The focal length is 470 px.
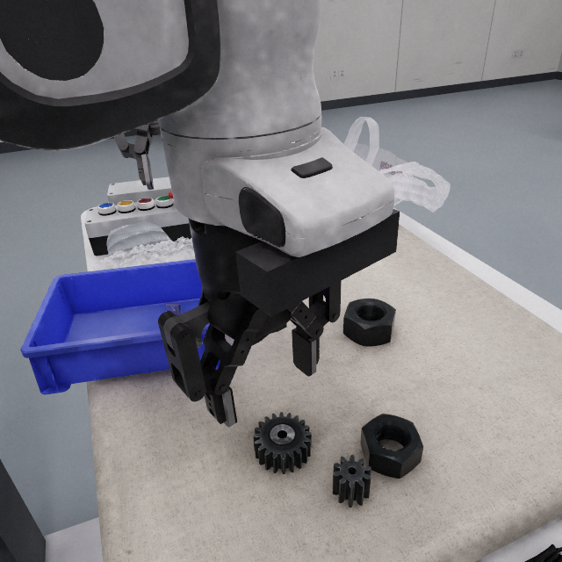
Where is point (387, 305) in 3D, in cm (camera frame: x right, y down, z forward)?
(12.4, 2.8, 54.3)

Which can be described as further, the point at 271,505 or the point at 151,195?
the point at 151,195

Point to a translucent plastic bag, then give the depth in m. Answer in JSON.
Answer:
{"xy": [386, 158], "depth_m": 0.875}

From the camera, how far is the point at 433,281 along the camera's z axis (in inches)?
25.07

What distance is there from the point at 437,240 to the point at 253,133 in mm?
686

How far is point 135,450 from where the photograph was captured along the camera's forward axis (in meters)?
0.420

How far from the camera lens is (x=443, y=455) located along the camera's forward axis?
1.321ft

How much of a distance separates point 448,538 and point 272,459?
14.5 cm

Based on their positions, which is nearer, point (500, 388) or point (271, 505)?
point (271, 505)

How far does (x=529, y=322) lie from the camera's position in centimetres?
55.3

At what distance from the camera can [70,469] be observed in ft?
4.273

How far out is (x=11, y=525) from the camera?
2.924 ft

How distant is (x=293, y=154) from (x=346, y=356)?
12.87 inches

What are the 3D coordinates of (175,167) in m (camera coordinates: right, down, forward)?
(-0.055, -0.059, 0.242)

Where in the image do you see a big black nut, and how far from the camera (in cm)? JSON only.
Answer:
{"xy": [378, 317], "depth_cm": 55.2}

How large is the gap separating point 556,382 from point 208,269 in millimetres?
390

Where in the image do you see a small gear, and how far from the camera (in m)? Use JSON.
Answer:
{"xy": [351, 489], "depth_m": 0.352}

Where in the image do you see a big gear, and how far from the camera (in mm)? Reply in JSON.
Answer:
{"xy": [283, 438], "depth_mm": 400}

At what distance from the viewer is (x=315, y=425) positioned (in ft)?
1.429

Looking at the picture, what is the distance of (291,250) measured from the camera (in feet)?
0.684

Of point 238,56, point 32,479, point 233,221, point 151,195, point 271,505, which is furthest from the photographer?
point 32,479
